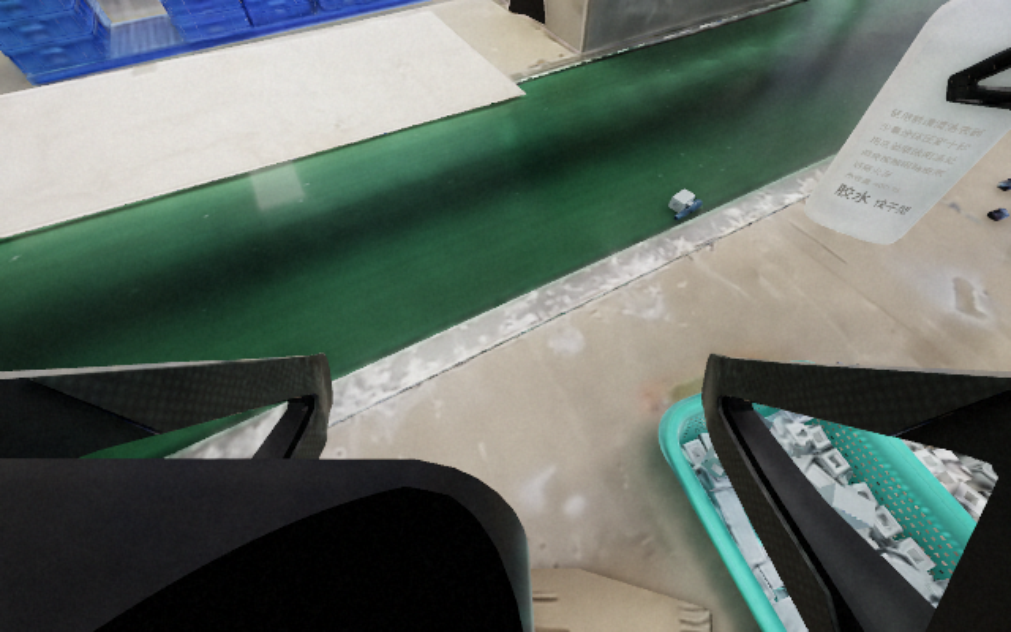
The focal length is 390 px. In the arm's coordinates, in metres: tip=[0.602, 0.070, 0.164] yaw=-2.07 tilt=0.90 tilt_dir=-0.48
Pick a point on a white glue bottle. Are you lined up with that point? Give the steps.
White glue bottle: at (924, 141)
Going straight down, the gripper lands at: (513, 507)
Gap right in the image ≈ 0.267 m
Gap up in the image ≈ 0.193 m
Image right, in the arm's axes = (cos(yaw), sin(yaw)) = (cos(-2.07), sin(-2.07)) = (-0.479, -0.878)
Image up, in the arm's axes = (-sin(yaw), cos(yaw)) = (0.878, -0.479)
Move = gap right × image right + gap up × image up = 0.267 × (-0.479, -0.878) + 0.193 × (0.878, -0.479) = (0.042, -0.327) m
Target = tip + move = (0.602, 0.070) + (0.042, -0.327) = (0.644, -0.257) m
Distance to move = √(0.042² + (-0.327)²) = 0.330 m
Lined up (within 0.02 m)? 0.330 ≥ 0.02, so no
